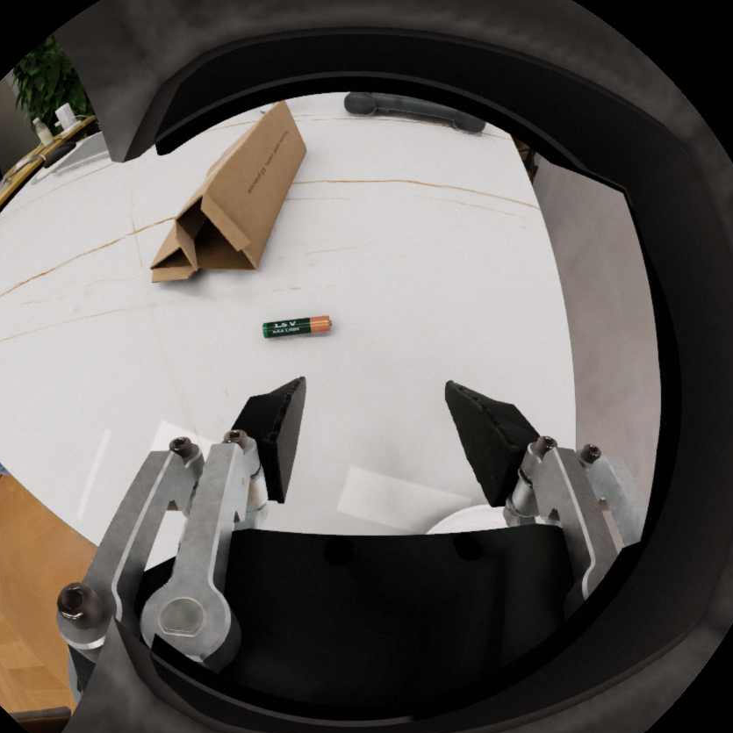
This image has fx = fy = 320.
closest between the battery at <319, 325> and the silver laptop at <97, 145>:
the battery
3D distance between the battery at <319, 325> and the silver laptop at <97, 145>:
75.5 cm
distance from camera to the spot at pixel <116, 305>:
21.3 cm
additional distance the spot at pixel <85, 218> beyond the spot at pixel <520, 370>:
8.2 cm
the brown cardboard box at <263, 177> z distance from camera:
22.4 cm
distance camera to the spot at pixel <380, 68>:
1.1 cm
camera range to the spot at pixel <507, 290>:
23.1 cm
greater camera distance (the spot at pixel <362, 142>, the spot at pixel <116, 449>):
the spot at pixel <362, 142>
